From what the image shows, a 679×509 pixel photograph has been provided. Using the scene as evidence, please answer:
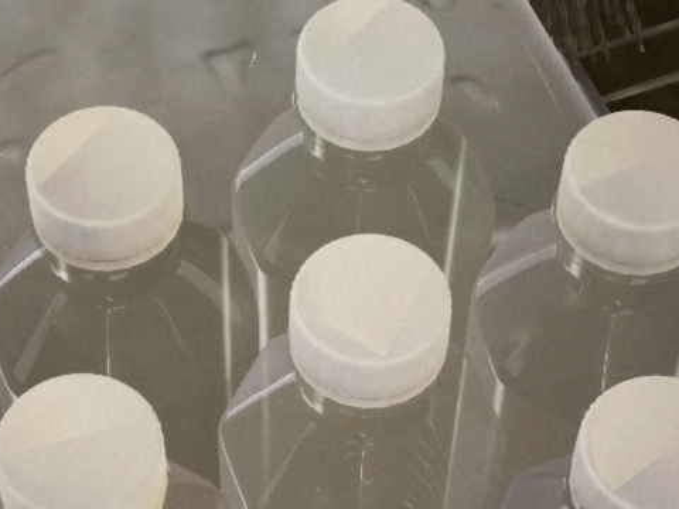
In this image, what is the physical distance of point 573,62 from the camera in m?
1.82

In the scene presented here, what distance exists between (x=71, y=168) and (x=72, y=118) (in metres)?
0.01

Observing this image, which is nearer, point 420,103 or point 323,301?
point 323,301

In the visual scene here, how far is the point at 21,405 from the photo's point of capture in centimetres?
35.2

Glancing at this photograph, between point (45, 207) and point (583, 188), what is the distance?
10.1cm

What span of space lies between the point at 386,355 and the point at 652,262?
60 mm

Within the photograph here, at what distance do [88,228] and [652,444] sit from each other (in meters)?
0.11

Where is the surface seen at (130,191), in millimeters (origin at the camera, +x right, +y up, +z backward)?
(-39, 12, -379)

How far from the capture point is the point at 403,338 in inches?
14.23

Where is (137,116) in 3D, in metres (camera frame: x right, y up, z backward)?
(-0.039, 0.027, -0.390)

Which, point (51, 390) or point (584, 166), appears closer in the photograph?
point (51, 390)

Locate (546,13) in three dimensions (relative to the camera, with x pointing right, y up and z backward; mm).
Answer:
(190, 222, -1866)

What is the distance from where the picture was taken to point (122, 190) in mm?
379

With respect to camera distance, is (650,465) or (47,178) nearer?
(650,465)

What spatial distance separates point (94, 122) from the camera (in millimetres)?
389

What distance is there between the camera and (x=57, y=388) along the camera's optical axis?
35.4cm

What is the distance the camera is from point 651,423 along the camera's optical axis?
1.156 feet

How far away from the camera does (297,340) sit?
0.37 meters

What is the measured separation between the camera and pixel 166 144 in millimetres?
386

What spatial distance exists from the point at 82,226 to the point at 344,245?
0.05 meters

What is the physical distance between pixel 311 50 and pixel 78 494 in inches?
4.22
